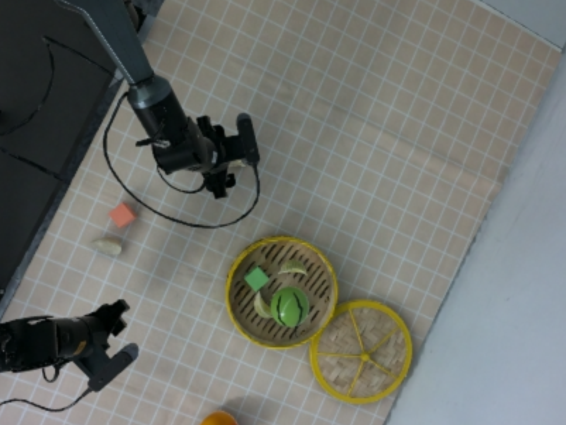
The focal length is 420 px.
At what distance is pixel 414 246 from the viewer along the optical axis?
909mm

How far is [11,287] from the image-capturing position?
0.821m

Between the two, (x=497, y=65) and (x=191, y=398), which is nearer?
(x=191, y=398)

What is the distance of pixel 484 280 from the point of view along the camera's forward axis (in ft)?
2.721

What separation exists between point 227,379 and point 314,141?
522 millimetres

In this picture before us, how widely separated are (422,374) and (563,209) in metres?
0.418

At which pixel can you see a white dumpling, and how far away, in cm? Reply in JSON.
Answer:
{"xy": [105, 243], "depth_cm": 81.4}

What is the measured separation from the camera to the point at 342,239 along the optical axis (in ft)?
2.923

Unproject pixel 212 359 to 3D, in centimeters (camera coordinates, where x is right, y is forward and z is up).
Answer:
(-14.5, 85.8, -30.2)

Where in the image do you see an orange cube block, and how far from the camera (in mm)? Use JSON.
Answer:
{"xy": [123, 216], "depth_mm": 807}

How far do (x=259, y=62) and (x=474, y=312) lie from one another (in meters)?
0.654

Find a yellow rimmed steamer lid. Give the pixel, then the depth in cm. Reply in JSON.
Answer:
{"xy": [357, 364], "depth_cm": 86.0}

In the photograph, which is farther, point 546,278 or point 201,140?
point 546,278

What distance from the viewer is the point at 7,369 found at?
1.638 feet

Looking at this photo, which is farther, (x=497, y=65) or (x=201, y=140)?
(x=497, y=65)

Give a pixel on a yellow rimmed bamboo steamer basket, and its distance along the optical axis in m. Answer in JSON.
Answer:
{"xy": [243, 324], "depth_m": 0.839}

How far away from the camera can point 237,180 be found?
2.846 ft

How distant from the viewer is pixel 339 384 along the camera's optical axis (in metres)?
0.866

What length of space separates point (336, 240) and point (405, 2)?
1.726ft

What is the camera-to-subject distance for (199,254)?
0.856m

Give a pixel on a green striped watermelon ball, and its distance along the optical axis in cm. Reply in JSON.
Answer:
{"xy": [287, 311], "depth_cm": 77.7}

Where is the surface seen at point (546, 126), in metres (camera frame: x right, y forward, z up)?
(0.548, 0.884, 0.178)
